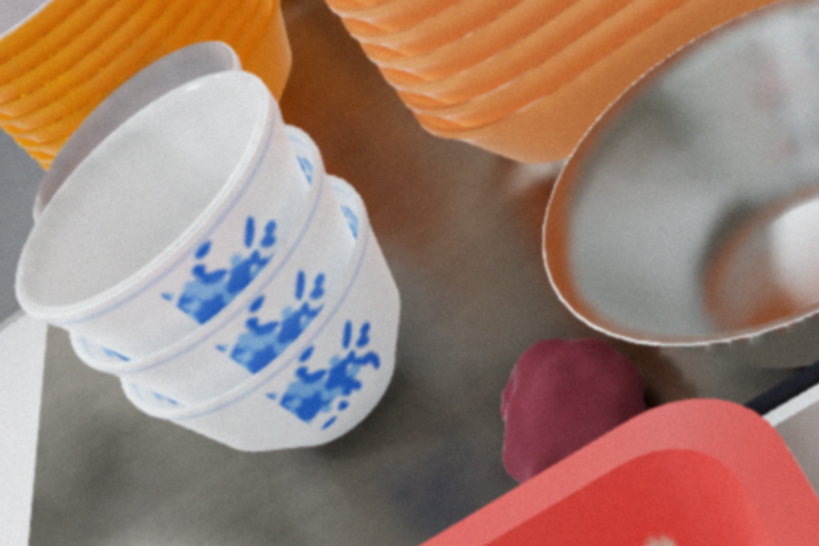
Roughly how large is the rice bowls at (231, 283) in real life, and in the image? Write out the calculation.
True size ≈ 14.3 cm
Edges: (96, 148), (364, 416)
Size in the image = √((364 - 96)² + (416 - 148)²) = 379 px
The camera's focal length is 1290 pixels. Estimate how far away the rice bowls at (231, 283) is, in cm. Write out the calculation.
Depth = focal length · true size / size in the image = 1290 · 14.3 / 379 = 48.7 cm
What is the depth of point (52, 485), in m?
0.585
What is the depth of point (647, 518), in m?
0.299
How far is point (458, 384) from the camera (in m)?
0.464
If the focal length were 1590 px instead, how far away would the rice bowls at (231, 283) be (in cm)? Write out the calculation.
Depth = focal length · true size / size in the image = 1590 · 14.3 / 379 = 60.0 cm
